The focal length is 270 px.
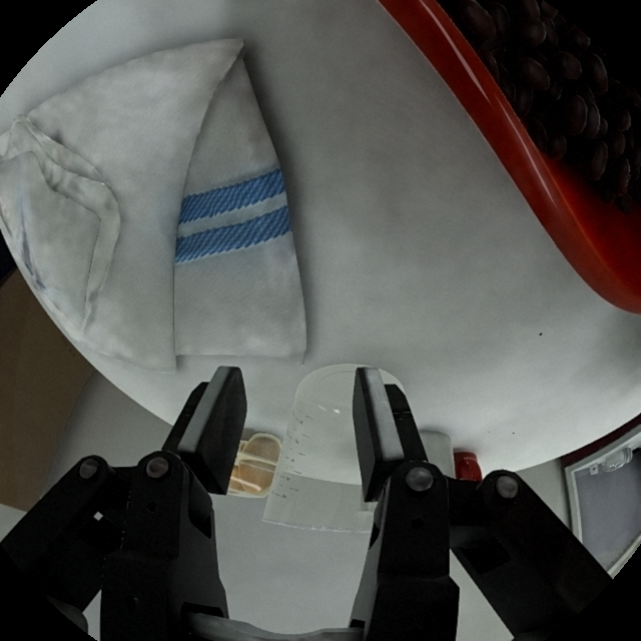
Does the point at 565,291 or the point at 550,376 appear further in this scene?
the point at 550,376

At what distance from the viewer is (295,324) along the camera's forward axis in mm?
120

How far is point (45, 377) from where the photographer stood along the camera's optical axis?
1.172ft

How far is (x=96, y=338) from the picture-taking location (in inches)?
6.26

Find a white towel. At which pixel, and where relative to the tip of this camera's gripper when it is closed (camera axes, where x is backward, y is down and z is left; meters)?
[171,258], offset (-0.010, -0.048, 0.055)

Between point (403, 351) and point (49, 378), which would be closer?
point (403, 351)

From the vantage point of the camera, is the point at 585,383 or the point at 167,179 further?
the point at 585,383

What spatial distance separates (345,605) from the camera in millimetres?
357

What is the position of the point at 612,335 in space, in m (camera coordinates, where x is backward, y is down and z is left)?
(-0.106, 0.010, -0.201)

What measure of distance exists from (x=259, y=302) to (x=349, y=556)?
65.0 cm

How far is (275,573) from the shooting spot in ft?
1.294

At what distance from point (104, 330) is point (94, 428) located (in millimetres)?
620

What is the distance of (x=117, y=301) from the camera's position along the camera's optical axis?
12.4 centimetres

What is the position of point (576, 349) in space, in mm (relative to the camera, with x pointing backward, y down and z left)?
(-120, 19, -169)

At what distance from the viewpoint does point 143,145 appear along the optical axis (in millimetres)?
64

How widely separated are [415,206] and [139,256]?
0.378 ft

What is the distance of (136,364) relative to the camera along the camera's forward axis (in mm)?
176

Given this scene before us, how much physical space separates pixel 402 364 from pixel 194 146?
0.140 meters
